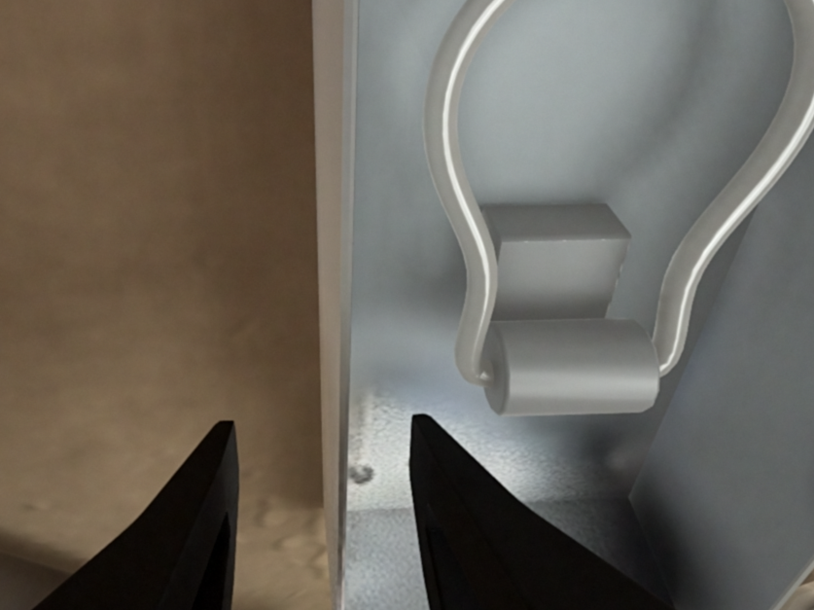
Cam-frame gripper up/down to face point <552, 322> = up
point <552, 322> depth along approach from the gripper tips = 2 centimetres
point <552, 322> lateral side relative to the gripper = right
point <708, 45> relative to gripper = 7 centimetres to the right / 7 centimetres up / 3 centimetres forward
